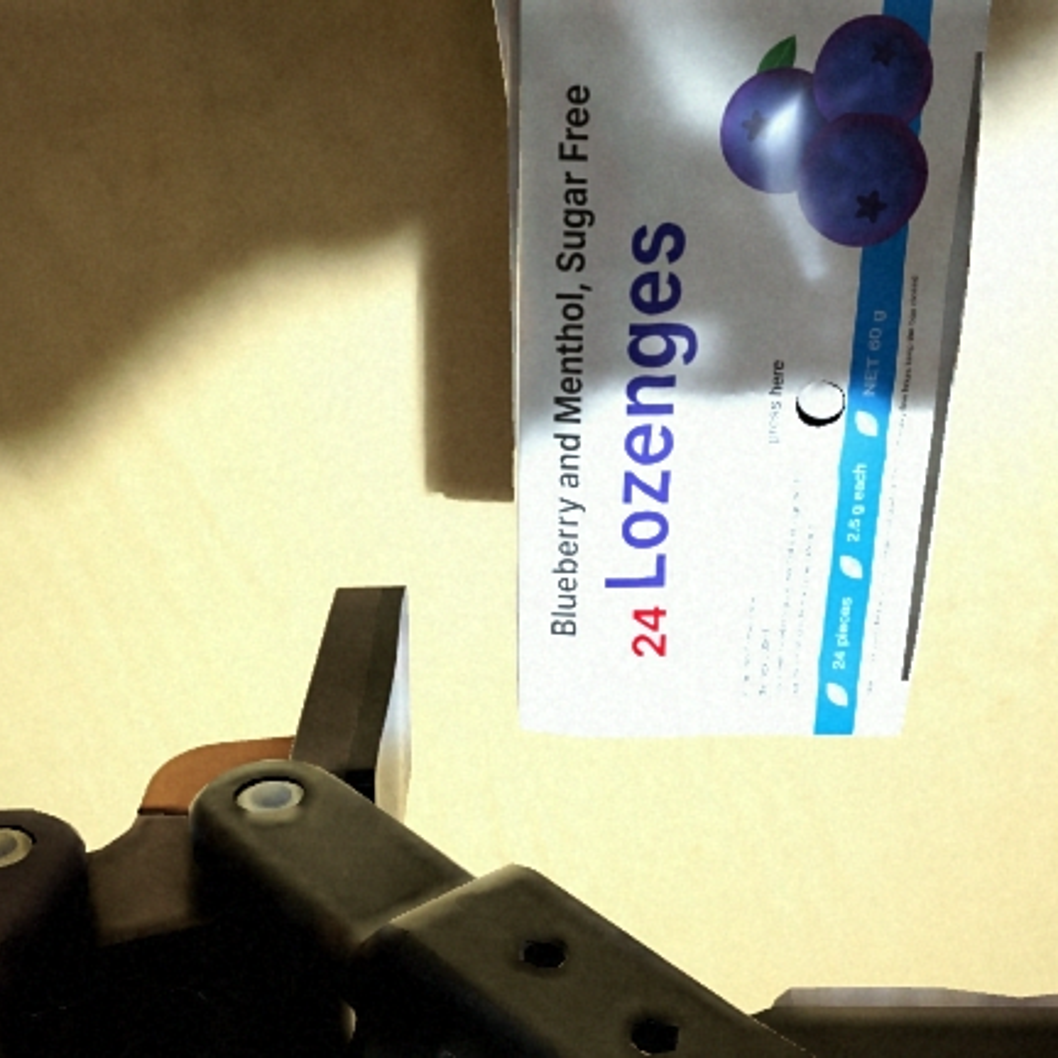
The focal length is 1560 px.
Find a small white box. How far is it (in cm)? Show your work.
Pixel: (765, 233)
Opposite edges: (517, 365), (954, 370)
Size in pixels = √((954 - 517)² + (370 - 365)²) = 437 px
Actual size ≈ 6.8 cm
Distance = focal length × actual size / size in pixels = 1560 × 6.8 / 437 = 24.3 cm
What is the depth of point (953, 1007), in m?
0.097
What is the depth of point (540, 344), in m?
0.234
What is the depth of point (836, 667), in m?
0.254
